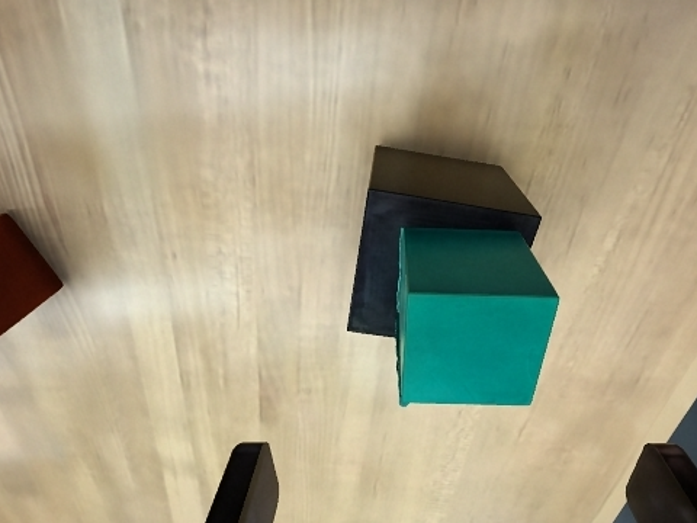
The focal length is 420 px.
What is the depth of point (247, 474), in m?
0.086
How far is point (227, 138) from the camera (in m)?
0.209
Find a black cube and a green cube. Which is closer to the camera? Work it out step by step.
Black cube: pixel (437, 204), depth ≈ 15.4 cm
Green cube: pixel (455, 307), depth ≈ 12.1 cm
Depths: 12.1 < 15.4
Closer: green cube
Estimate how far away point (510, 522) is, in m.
0.370
